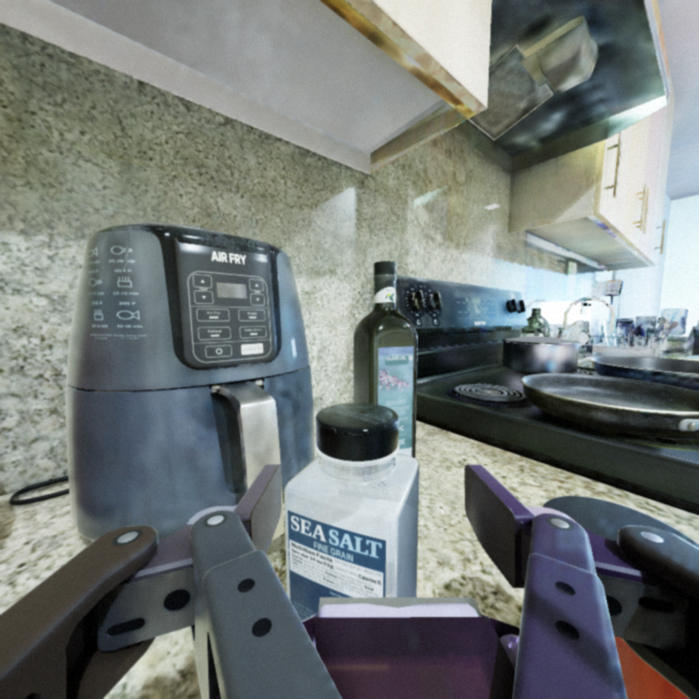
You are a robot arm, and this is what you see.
Find the depth of the frying pan at (658, 416). [centimetres] Answer: 39.6 cm
Find the depth of the pot at (564, 355). [centimetres] Answer: 86.4 cm
Find the depth of the air fryer at (131, 280). [centimetres] Answer: 25.0 cm
Find the depth of the point at (223, 458). [centimetres] Answer: 28.6 cm
